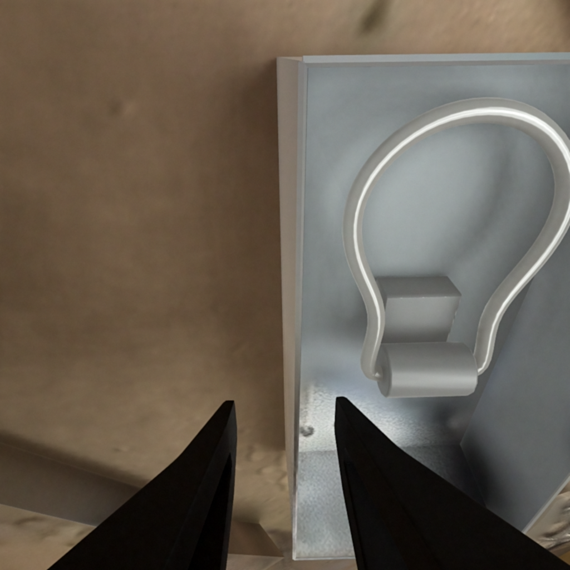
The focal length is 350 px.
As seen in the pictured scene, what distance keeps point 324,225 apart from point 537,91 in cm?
7.1

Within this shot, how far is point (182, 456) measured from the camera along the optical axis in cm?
7.4

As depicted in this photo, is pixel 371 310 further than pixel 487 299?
No

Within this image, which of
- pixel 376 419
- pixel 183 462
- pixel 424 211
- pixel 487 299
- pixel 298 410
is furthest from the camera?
pixel 376 419

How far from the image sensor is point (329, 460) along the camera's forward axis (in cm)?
19.1

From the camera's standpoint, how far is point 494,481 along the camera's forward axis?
0.537 feet

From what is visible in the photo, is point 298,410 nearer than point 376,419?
Yes

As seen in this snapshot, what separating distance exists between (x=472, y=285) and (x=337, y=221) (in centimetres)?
6.2

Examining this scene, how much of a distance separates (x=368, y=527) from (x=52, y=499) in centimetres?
13.6

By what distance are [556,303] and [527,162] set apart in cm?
5.1

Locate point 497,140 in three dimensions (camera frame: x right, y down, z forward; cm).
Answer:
(6.5, -4.4, 10.8)

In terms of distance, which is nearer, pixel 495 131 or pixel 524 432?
pixel 495 131

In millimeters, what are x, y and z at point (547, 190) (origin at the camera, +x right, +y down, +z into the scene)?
(87, -31, 117)

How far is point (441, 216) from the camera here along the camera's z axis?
12.1 cm

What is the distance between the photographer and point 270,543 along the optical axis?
0.213 meters

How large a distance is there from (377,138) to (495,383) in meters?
0.127

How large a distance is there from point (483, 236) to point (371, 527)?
0.328ft

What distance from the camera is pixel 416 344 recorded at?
12.4 cm

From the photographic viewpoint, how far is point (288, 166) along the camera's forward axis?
0.082m

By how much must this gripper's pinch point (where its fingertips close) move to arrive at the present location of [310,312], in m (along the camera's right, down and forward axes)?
(0.010, -0.029, 0.032)

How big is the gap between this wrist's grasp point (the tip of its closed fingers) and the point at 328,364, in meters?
0.052

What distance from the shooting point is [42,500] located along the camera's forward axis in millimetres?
145

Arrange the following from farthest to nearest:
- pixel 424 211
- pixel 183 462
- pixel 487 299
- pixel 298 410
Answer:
1. pixel 487 299
2. pixel 424 211
3. pixel 298 410
4. pixel 183 462

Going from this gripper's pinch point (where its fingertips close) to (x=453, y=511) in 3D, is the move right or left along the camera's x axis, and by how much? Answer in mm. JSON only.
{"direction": "right", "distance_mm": 26}

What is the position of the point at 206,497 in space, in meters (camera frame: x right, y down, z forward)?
(-0.015, 0.042, 0.069)

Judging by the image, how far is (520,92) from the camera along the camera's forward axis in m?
0.101

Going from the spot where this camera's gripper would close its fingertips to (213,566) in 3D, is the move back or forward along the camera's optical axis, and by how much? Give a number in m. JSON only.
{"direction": "back", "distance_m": 0.030}
